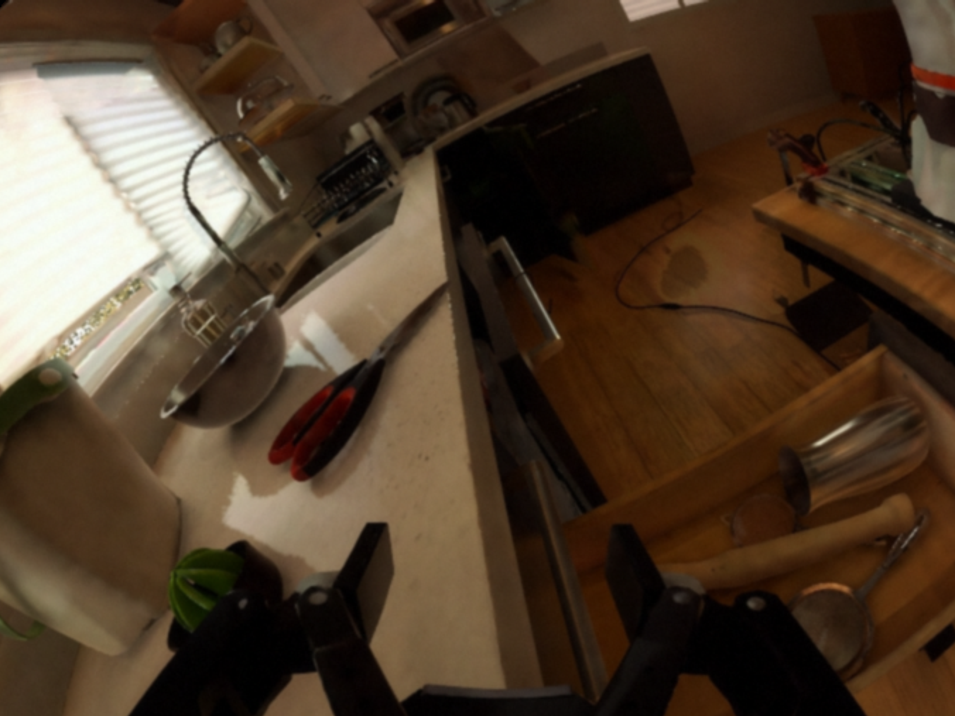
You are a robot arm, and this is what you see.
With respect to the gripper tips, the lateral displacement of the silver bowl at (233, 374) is 27.0cm left.
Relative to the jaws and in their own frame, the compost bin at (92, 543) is 31.0cm left, 7.5cm down and 5.6cm forward.
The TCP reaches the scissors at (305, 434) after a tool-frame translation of 14.1cm left, 1.5cm down and 15.2cm forward.
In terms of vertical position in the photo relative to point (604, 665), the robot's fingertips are further up.
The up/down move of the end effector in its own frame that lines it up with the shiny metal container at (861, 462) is 4.8cm down.
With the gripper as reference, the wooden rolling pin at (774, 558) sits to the right.
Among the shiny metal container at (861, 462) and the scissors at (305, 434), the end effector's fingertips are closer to the scissors.
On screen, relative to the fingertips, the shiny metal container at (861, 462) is higher.
